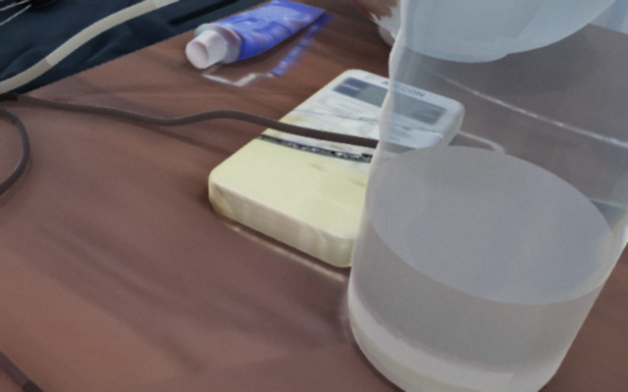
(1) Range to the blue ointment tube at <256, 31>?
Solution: 30.0 centimeters.
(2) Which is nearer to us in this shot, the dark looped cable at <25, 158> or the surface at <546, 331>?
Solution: The surface at <546, 331>.
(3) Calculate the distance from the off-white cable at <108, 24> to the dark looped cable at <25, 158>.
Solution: 6.4 centimeters.
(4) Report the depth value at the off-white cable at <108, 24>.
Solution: 23.4 centimeters.
